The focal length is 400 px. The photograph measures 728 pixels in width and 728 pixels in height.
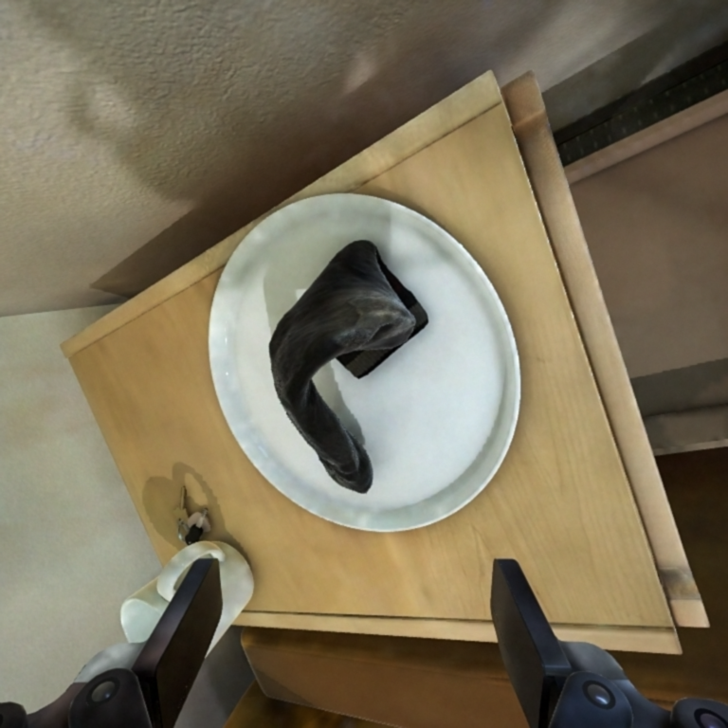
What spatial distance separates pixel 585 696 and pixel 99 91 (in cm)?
38.7

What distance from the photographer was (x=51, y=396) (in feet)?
2.084

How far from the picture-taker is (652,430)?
483mm

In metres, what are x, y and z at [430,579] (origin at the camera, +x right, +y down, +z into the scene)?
(0.057, 0.185, 0.342)

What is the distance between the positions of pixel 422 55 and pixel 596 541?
428 millimetres

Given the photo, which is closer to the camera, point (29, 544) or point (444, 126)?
point (444, 126)

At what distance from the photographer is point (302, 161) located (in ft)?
1.573

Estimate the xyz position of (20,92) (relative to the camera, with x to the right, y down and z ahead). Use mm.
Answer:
(-215, -170, 249)

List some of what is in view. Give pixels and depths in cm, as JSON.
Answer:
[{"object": "black sock", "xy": [352, 309], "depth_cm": 20.3}]

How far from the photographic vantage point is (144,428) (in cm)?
46.4

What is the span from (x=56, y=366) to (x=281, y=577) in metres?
0.524

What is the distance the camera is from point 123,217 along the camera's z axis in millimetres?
451

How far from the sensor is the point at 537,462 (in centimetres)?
27.8

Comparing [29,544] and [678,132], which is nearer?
[678,132]

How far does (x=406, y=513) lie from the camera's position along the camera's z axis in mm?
322

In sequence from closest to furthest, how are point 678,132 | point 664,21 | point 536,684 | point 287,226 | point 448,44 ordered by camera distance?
point 536,684 → point 287,226 → point 448,44 → point 678,132 → point 664,21

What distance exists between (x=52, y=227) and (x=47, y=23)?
10.07 inches

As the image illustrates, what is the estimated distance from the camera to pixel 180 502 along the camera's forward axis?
1.522 feet
